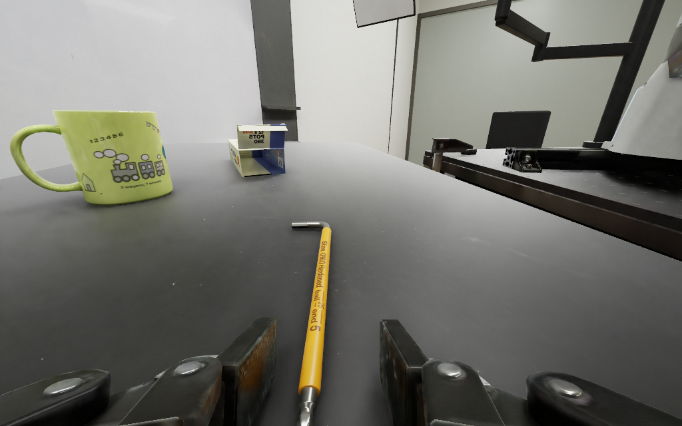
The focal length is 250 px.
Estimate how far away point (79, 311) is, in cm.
12.7
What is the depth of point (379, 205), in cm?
28.3
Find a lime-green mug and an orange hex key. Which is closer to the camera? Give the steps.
Lime-green mug: pixel (109, 164), depth: about 26.0 cm
Orange hex key: pixel (308, 383), depth: about 8.5 cm
Comparison: 8.5 < 26.0
Answer: orange hex key
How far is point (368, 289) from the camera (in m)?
0.144
